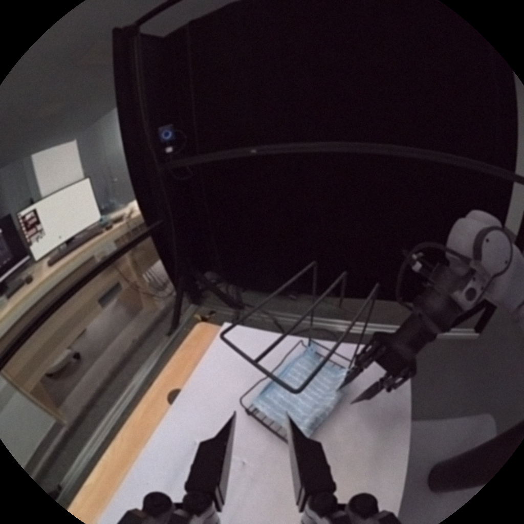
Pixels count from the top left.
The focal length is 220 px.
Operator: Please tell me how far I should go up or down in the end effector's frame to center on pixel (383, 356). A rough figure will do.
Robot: The up/down move of the end effector in its own frame that lines it up with pixel (383, 356) is 2 inches down.
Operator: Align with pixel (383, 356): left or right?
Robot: Relative to the end effector, pixel (383, 356) falls on the right.
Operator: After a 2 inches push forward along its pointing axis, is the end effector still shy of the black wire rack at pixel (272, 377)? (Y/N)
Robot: Y
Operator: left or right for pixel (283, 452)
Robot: In the photo, pixel (283, 452) is found to the right of the gripper.
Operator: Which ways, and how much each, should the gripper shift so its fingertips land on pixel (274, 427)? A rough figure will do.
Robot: The gripper-frame move from the fingertips to pixel (274, 427) is 1 inch right, 9 inches down and 9 inches forward.
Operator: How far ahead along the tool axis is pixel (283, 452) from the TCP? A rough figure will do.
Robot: The forward offset of pixel (283, 452) from the gripper's fingertips along the approach axis is 7 inches.
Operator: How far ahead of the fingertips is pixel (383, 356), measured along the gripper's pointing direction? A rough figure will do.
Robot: Along the tool axis, pixel (383, 356) sits beyond the tool tip by 6 inches.
